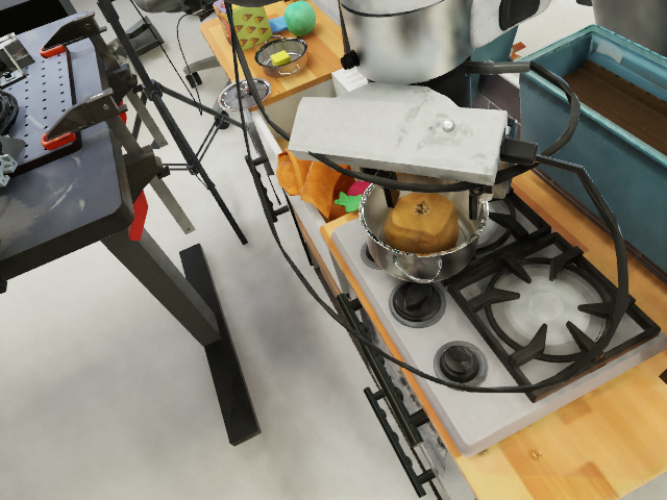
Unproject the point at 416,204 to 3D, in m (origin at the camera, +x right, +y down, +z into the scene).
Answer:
(0.085, -0.047, 0.457)

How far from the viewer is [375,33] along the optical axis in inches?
10.45

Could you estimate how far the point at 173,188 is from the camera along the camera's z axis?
5.218 feet

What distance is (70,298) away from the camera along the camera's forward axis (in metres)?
1.356

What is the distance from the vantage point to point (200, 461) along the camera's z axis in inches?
39.03

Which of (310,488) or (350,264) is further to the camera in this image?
(310,488)

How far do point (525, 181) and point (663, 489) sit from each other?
685 mm

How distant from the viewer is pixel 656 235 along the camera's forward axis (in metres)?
0.394

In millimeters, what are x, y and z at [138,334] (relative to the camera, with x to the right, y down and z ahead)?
(-542, 235, 1230)

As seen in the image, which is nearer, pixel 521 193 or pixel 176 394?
pixel 521 193

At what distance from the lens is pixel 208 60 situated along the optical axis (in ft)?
6.164

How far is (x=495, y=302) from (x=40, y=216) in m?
0.493

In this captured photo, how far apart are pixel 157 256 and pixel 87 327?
561 mm

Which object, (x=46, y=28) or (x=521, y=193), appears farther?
(x=46, y=28)

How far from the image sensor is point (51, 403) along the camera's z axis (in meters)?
1.147

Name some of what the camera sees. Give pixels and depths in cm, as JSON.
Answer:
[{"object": "green ball", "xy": [299, 26], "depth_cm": 87.0}, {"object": "black tripod stand", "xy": [154, 94], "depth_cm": 122.8}, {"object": "stove knob", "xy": [408, 305], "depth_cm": 44.7}, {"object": "small steel pan", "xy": [289, 69], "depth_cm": 80.4}]

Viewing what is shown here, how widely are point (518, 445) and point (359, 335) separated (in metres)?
0.183

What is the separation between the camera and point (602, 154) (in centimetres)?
40.2
